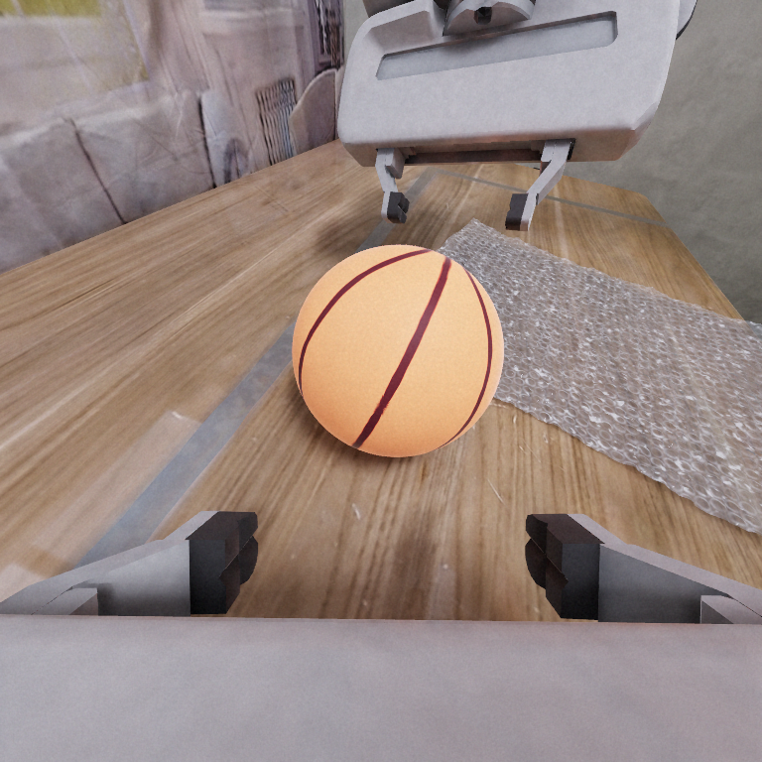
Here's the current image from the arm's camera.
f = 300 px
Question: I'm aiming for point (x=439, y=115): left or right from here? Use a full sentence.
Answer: To bring the tool in line with point (x=439, y=115), nudge it right.

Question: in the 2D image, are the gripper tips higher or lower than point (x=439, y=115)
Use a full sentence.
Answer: In the 2D image, the gripper tips appear lower than point (x=439, y=115).

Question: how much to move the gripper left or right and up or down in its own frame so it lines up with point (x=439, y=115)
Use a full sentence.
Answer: The in-plane displacement from the gripper axis to point (x=439, y=115) amounts to 34 millimetres to the right and 216 millimetres up.

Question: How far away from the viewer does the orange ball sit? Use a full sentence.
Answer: The orange ball lies at roughly 116 millimetres from the camera.

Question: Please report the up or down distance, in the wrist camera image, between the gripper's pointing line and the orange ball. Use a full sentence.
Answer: In the wrist camera image, the vertical offset of the orange ball from the gripper's pointing line is 68 millimetres up.

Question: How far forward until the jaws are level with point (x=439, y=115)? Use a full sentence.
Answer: The forward distance from the fingertips along the gripper's pointing direction to point (x=439, y=115) is 116 millimetres.

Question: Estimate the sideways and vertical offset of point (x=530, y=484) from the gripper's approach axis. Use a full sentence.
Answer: To line the gripper up with point (x=530, y=484) in its own frame, it should move 93 millimetres to the right and 26 millimetres down.

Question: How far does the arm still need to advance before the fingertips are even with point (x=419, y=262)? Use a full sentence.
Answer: Measured along the approach axis, the fingertips are short of point (x=419, y=262) by 44 millimetres.

